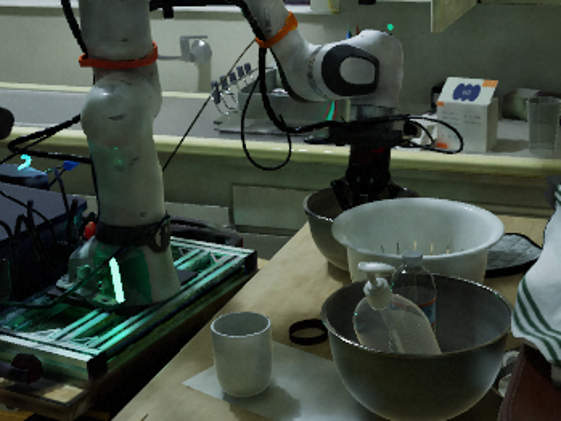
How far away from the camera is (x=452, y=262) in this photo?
4.900 feet

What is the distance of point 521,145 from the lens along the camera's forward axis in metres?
2.57

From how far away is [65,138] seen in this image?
2799mm

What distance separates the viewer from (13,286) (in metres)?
1.87

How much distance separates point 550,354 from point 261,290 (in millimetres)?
756

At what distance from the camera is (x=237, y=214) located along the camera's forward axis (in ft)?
8.95

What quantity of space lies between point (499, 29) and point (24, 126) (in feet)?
4.39

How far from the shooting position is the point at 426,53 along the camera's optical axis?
295.4 centimetres

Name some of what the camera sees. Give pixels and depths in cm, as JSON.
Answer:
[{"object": "cup", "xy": [237, 344], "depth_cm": 138.3}, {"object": "clear pump bottle", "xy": [402, 318], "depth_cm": 122.1}]

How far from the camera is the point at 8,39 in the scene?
3427 mm

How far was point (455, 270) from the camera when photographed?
1.50 meters

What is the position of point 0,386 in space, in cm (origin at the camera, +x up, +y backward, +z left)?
(-27.7, -164.6, 43.8)

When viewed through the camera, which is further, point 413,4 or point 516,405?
point 413,4

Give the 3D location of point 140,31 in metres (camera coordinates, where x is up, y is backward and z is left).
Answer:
(0.283, -1.677, 0.220)

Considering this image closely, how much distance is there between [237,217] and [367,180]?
95.0cm

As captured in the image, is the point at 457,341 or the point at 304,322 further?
the point at 304,322

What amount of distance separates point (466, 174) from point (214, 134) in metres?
0.70
